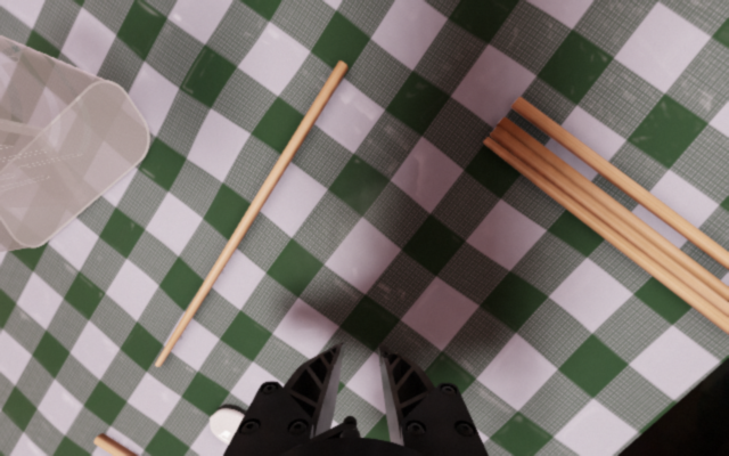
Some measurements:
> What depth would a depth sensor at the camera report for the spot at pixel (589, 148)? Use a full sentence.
Measured from the camera, the spot at pixel (589, 148) is 15.7 cm away.
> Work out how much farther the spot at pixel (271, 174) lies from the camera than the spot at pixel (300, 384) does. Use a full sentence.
The depth of the spot at pixel (271, 174) exceeds that of the spot at pixel (300, 384) by 5.7 cm.
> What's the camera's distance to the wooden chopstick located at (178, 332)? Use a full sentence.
The estimated depth of the wooden chopstick located at (178, 332) from the camera is 20.4 cm.
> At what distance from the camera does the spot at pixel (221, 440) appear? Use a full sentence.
The distance between the lens and the spot at pixel (221, 440) is 20.6 cm.
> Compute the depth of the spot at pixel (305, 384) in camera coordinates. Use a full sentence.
The estimated depth of the spot at pixel (305, 384) from the camera is 13.2 cm.
